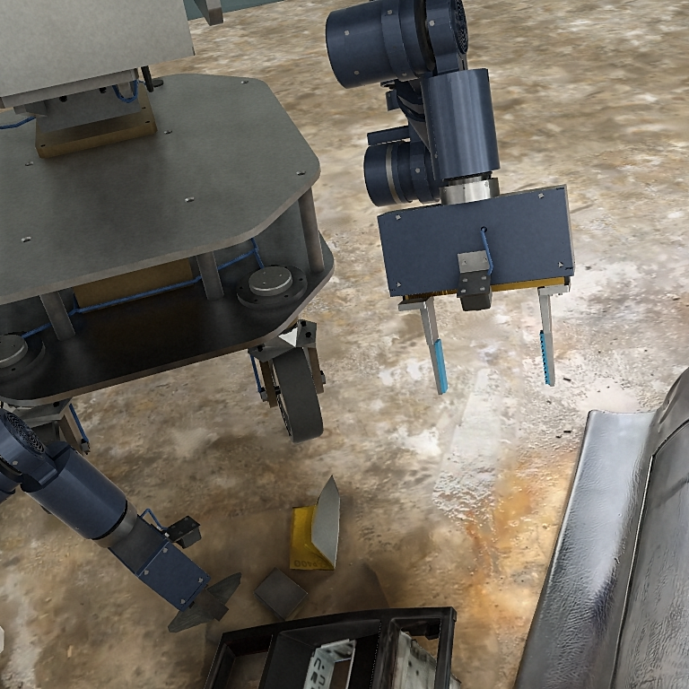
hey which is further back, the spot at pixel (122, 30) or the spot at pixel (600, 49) The spot at pixel (600, 49).
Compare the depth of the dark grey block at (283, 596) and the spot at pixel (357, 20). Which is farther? The dark grey block at (283, 596).
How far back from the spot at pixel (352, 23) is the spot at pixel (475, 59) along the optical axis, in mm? Approx. 1726 mm.
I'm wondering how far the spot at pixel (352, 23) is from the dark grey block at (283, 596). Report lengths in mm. Approx. 657 mm.
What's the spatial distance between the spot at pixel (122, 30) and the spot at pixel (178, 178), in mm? Approx. 202 mm.
